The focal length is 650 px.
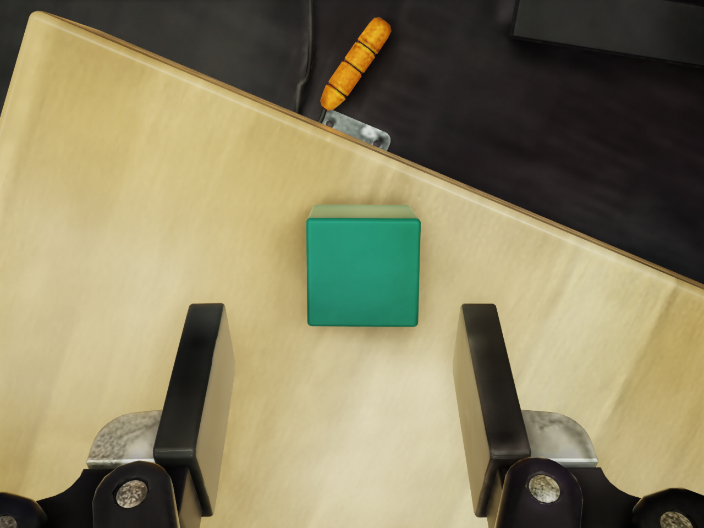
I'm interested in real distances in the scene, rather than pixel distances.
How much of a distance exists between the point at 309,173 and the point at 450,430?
3.21 inches

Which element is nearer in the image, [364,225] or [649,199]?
[364,225]

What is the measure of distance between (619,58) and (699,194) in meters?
0.218

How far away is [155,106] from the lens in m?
0.164

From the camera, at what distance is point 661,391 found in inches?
7.13

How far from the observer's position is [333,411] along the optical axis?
182mm

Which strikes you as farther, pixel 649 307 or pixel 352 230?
pixel 649 307

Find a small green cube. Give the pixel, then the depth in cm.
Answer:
[344, 263], 14.6 cm

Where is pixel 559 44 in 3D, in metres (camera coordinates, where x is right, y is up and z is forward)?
(0.255, 0.269, 0.802)

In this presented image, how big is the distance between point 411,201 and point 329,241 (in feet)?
0.111

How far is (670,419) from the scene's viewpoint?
18.3 centimetres

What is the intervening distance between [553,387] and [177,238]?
4.32 inches

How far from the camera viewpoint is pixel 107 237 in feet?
0.563

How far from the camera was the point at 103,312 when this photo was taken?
176 millimetres

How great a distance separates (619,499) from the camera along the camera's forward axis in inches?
4.14

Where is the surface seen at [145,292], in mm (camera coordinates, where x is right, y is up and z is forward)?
(-55, -8, 175)

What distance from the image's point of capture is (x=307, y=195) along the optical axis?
0.555 feet

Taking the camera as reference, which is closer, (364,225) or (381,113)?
(364,225)
